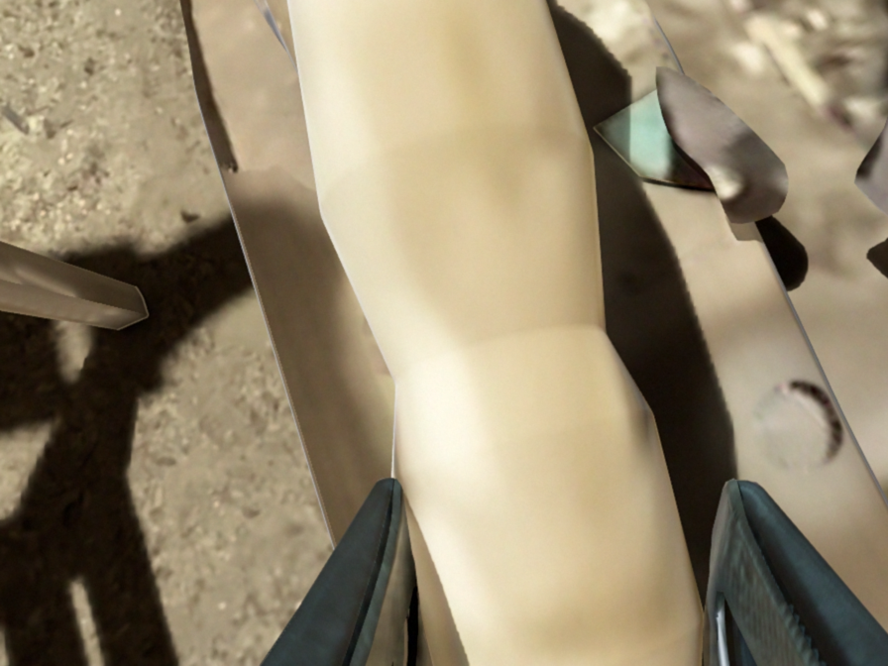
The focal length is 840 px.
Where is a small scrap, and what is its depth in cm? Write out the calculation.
Position in the image: (695, 134)
Edge pixels: (639, 99), (765, 217)
Span in pixels = sqrt((765 - 639)^2 + (217 - 99)^2) = 173 px
Real span ≈ 4.3 cm
Distance from the camera = focal length * real span / span in pixels = 840 * 4.3 / 173 = 20.9 cm
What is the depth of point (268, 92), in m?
0.413
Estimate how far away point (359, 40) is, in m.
0.104
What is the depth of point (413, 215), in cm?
9.7
